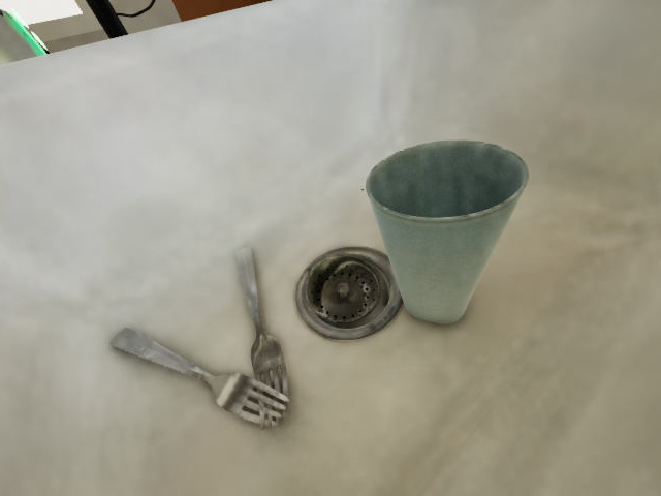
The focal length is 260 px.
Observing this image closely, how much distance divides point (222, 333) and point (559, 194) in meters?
0.373

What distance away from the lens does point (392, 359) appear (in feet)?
0.674

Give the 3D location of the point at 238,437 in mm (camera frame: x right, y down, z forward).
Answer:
(-66, 138, 189)

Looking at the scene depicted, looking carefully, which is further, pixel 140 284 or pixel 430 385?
pixel 140 284

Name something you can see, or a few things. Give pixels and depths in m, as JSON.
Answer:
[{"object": "sink drain strainer", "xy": [360, 292], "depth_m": 0.282}, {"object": "light blue cup", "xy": [439, 251], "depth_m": 0.140}, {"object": "fork", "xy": [227, 385], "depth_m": 0.211}]

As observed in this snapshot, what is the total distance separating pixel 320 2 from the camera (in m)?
0.292

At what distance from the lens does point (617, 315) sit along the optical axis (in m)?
0.161

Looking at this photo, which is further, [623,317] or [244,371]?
[244,371]

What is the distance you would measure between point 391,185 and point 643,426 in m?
0.166

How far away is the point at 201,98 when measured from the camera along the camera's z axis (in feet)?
0.887

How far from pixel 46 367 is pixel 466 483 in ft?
1.057

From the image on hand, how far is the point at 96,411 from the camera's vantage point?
0.211 meters

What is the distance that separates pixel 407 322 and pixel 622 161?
24.3 cm

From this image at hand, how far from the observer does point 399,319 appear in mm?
231

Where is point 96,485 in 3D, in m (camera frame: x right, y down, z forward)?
(-0.153, 0.157, 0.176)

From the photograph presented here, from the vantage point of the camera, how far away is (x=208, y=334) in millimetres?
254

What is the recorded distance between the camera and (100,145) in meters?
0.245

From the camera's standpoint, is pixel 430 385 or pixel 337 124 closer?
pixel 430 385
